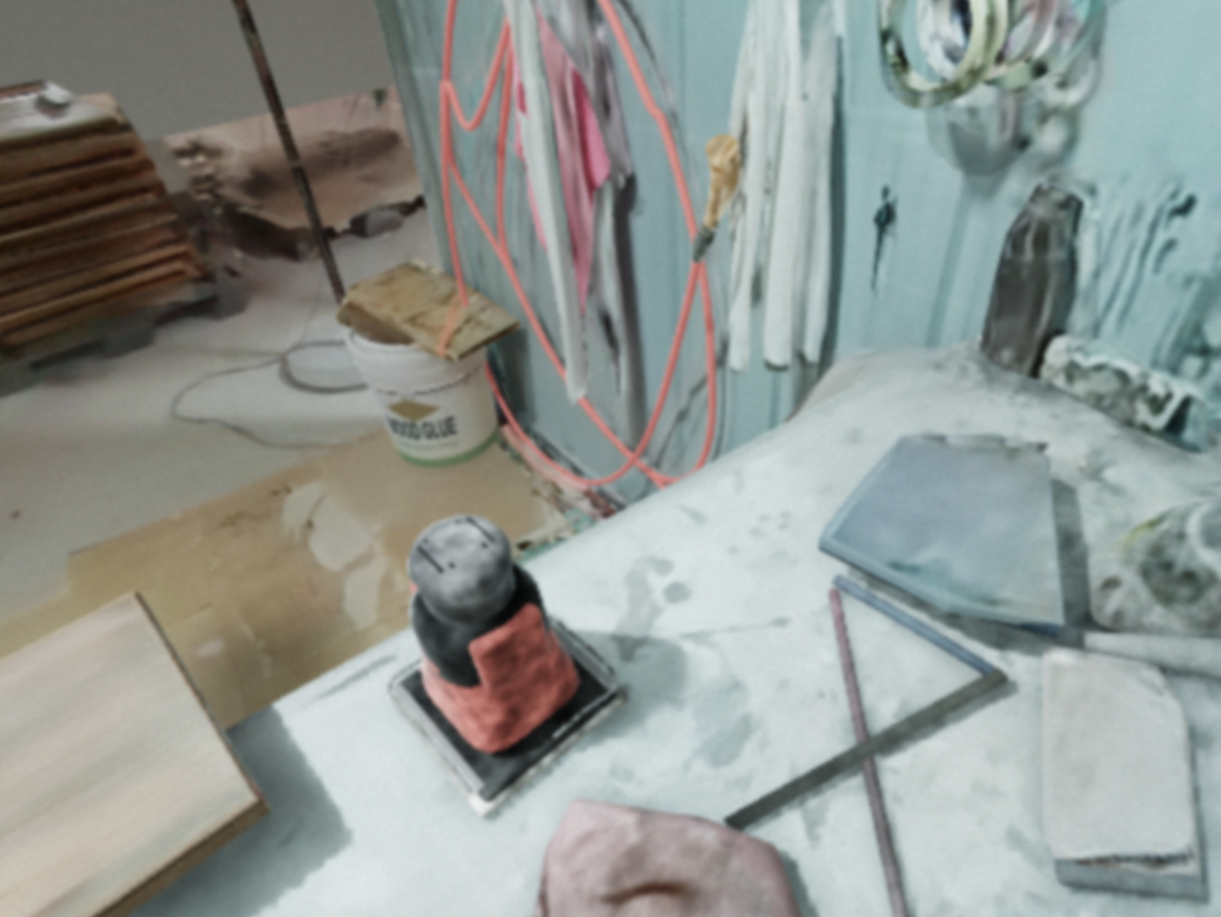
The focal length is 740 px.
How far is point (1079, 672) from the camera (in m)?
0.427
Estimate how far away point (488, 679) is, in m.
0.368
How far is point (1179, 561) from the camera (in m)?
0.459
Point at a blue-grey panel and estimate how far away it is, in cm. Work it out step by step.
Position in the image: (960, 488)
Edge pixels: (867, 475), (1059, 561)
Size in the image = √((1059 − 867)² + (561 − 475)²) = 210 px
Real size ≈ 13.0 cm
Distance from the camera = focal length × real size ÷ size in the image = 740 × 13.0 ÷ 210 = 45.8 cm
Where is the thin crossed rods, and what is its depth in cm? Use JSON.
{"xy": [862, 739], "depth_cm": 41.0}
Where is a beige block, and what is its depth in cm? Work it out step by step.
Position in the image: (1129, 747)
Edge pixels: (1043, 772), (1193, 772)
Size in the image = 1193 − 1043 = 150 px
Real size ≈ 7.6 cm
Distance from the camera = focal length × real size ÷ size in the image = 740 × 7.6 ÷ 150 = 37.5 cm
